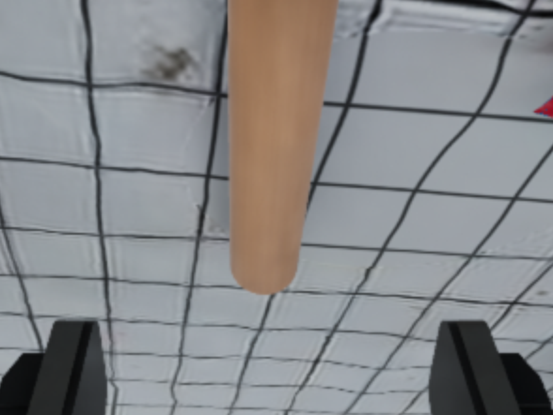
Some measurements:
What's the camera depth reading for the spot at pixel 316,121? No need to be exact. 8 inches
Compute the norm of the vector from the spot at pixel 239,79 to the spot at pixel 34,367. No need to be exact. 4 inches
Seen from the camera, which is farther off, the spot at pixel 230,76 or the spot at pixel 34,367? The spot at pixel 230,76
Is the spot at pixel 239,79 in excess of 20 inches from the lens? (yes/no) No
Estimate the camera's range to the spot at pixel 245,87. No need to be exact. 8 inches
